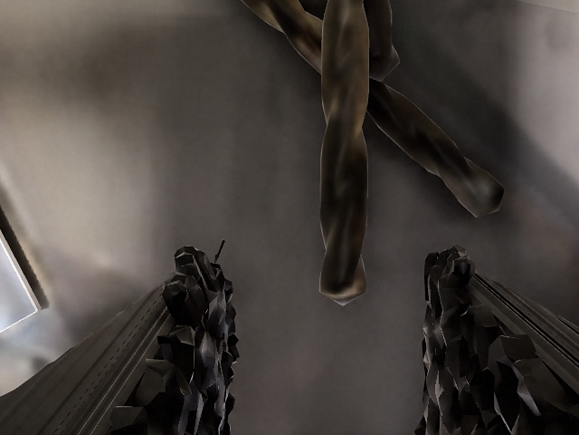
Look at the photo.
Any idea how far the point at (389,84) is from the point at (179,193), in centimeters? Write numbers in words.
Three centimetres.
Could you work out the distance between the point at (302,316) and the point at (546,9), in centimeters? Write numbers in words.
Six centimetres.
Find the depth of the point at (179,193). I need it in centimeters. Write numbers in words.
Twelve centimetres.
If I'm looking through this camera, how far away is the point at (546,9), in centimeters? Write numbers in words.
Twelve centimetres.
How far is the point at (262,177) away from the point at (446,212), in centimeters? Write numbers in words.
Three centimetres.
Distance of the point at (302,316) from the lens, in centimeters? Write numbers in words.
Twelve centimetres.
How far is the point at (262,177) from where the picture was taken, in centimeters? Write numbers in words.
Twelve centimetres.
